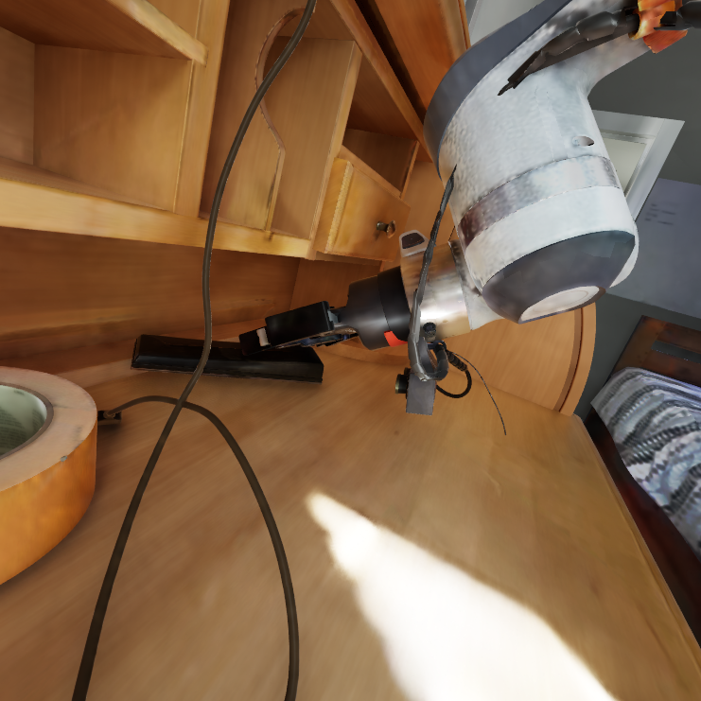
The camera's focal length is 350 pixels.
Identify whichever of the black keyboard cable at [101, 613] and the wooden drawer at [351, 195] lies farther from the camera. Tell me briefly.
I'd go with the wooden drawer.

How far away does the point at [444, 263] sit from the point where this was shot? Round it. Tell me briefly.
Roughly 29 cm from the viewpoint.

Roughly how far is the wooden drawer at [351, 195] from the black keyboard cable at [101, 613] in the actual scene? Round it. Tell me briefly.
Roughly 32 cm.

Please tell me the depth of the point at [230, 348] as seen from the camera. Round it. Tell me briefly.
I'd estimate 36 cm.

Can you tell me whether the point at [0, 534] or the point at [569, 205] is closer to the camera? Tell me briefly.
It's the point at [0, 534].

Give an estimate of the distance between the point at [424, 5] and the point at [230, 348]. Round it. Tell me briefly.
approx 33 cm

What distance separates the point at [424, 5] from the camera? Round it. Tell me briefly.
Somewhere near 26 cm.

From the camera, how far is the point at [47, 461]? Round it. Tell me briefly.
It's 15 cm away.

